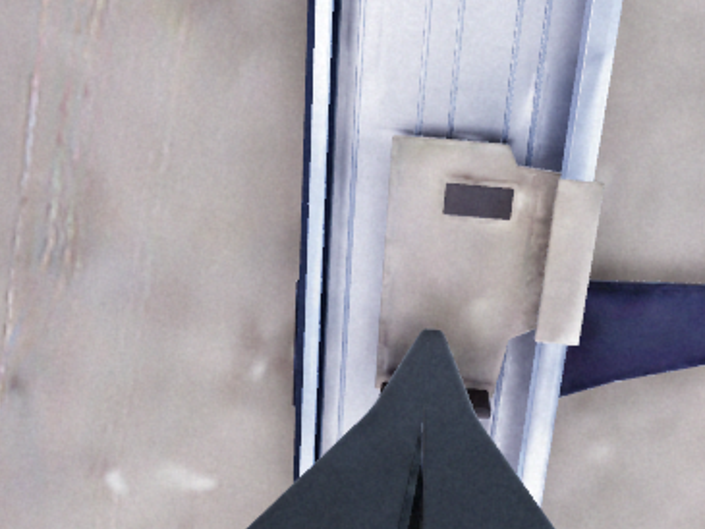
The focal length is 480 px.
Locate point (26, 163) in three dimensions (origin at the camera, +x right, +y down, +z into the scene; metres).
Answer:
(-0.076, -0.028, 0.130)

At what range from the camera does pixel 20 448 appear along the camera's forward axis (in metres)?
0.152

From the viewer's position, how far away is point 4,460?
153 millimetres

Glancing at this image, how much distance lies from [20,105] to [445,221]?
0.349ft

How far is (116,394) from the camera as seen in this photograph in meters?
0.145

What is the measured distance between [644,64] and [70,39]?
14.2cm

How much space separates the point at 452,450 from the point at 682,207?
100 mm

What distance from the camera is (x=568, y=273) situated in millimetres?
93

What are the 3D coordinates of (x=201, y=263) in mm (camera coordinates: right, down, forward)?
(-36, -3, 133)

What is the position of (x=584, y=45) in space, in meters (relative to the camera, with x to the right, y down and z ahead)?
(0.044, -0.042, 0.078)

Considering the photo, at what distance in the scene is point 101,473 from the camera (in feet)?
0.498

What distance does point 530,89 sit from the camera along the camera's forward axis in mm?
91

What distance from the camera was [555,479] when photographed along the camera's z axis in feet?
0.459

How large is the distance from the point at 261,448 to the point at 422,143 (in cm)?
9.6

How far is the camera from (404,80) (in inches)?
3.77

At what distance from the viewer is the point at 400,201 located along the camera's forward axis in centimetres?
10.0
